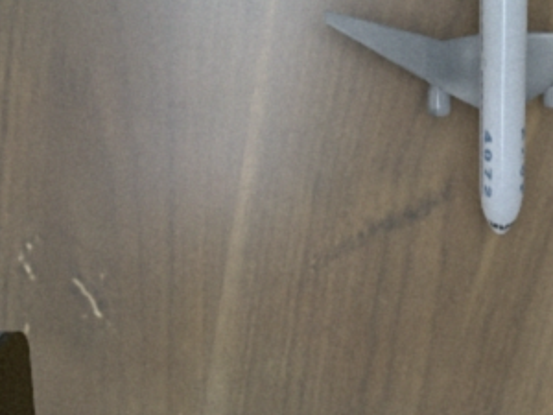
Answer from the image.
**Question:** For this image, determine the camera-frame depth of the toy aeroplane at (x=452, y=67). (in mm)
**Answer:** 257

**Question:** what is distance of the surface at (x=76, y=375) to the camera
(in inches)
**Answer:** 13.0

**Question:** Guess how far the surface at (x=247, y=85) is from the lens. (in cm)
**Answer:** 27.7

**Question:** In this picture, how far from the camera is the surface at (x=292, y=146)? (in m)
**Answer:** 0.285

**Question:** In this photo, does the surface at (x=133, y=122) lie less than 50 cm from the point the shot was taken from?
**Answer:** Yes

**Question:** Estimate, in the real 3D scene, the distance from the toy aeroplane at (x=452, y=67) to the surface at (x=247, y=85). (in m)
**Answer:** 0.079

